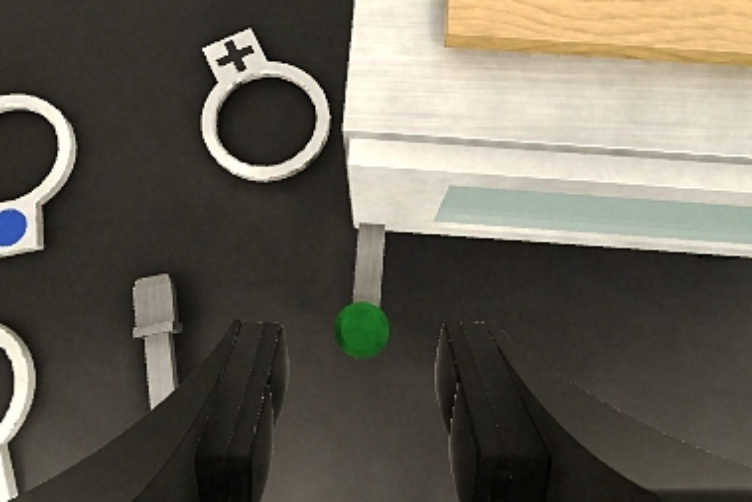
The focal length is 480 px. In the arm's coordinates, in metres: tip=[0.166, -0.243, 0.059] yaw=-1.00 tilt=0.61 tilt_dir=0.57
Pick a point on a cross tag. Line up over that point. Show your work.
Cross tag: pixel (231, 52)
Where the gripper would land: (361, 350)
Offset right in the image ≈ -0.064 m
Offset up in the image ≈ 0.147 m
Image right, in the arm's axes = (cos(yaw), sin(yaw)) = (cos(-1.00), sin(-1.00)) = (0.540, -0.841)
Image up, in the arm's axes = (-sin(yaw), cos(yaw)) = (0.841, 0.540)
Move = offset right × image right + offset up × image up = -0.064 × (0.540, -0.841) + 0.147 × (0.841, 0.540) = (0.089, 0.133) m
Goal = tip + move = (0.166, -0.243) + (0.089, 0.133) = (0.255, -0.110) m
Length of the move = √(0.089² + 0.133²) = 0.160 m
Lined up before moving (within 0.02 m)? 0.160 ≥ 0.02, so no
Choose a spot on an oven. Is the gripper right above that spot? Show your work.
Oven: pixel (449, 125)
Where the gripper would land: (361, 350)
Offset right in the image ≈ 0.025 m
Offset up in the image ≈ 0.058 m
Image right, in the arm's axes = (cos(yaw), sin(yaw)) = (cos(-1.00), sin(-1.00)) = (0.540, -0.841)
Image up, in the arm's axes = (-sin(yaw), cos(yaw)) = (0.841, 0.540)
Move = offset right × image right + offset up × image up = 0.025 × (0.540, -0.841) + 0.058 × (0.841, 0.540) = (0.062, 0.010) m
Goal = tip + move = (0.166, -0.243) + (0.062, 0.010) = (0.228, -0.233) m
Length of the move = √(0.062² + 0.010²) = 0.063 m
Lined up (within 0.02 m)? 0.063 ≥ 0.02, so no
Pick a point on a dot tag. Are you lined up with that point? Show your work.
Dot tag: pixel (20, 225)
Where the gripper would land: (361, 350)
Offset right in the image ≈ -0.153 m
Offset up in the image ≈ 0.059 m
Image right, in the arm's axes = (cos(yaw), sin(yaw)) = (cos(-1.00), sin(-1.00)) = (0.540, -0.841)
Image up, in the arm's axes = (-sin(yaw), cos(yaw)) = (0.841, 0.540)
Move = offset right × image right + offset up × image up = -0.153 × (0.540, -0.841) + 0.059 × (0.841, 0.540) = (-0.033, 0.161) m
Goal = tip + move = (0.166, -0.243) + (-0.033, 0.161) = (0.133, -0.082) m
Length of the move = √((-0.033)² + 0.161²) = 0.164 m
Lined up (within 0.02 m)? 0.164 ≥ 0.02, so no
